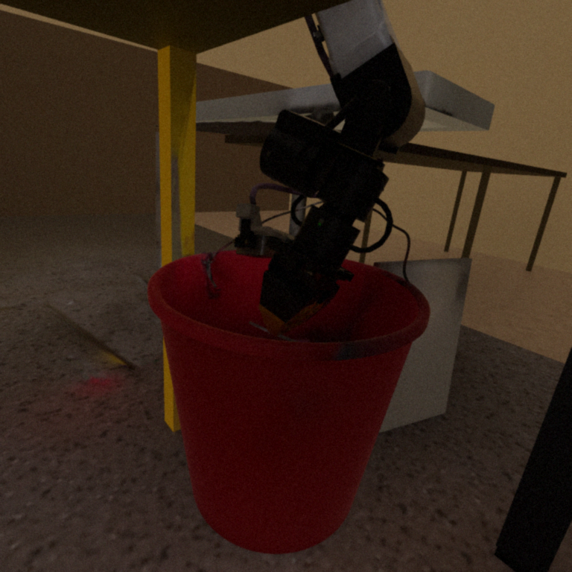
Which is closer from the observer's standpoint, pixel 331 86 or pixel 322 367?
pixel 322 367

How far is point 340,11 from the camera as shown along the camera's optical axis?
11.71 inches

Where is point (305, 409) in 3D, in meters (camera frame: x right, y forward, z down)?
(0.015, 0.261, 0.092)

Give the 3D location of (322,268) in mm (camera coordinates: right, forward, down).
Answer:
(34, 330, -17)

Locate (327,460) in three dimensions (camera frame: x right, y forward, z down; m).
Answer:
(0.035, 0.294, 0.148)

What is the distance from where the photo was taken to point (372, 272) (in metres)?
0.43

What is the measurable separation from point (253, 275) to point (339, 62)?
26.3 centimetres

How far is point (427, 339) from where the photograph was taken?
1.674ft

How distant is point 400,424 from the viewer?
53.5cm

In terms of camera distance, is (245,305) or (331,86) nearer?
(245,305)

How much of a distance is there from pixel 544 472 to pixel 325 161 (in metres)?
0.35

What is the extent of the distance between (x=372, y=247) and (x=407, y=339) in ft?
0.32

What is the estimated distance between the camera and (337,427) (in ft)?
0.91

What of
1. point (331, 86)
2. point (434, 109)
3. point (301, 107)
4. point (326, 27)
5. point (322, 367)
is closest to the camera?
point (322, 367)

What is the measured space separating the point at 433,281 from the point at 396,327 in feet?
0.47

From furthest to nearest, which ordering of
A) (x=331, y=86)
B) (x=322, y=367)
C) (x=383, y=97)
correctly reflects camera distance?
(x=331, y=86)
(x=383, y=97)
(x=322, y=367)

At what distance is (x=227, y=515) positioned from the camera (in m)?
0.33

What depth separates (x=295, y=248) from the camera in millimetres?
352

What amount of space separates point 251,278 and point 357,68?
0.27 m

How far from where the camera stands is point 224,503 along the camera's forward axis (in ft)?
1.08

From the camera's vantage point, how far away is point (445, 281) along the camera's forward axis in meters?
0.49

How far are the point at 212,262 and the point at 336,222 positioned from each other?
0.539 ft

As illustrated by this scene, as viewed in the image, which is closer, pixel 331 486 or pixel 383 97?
pixel 383 97
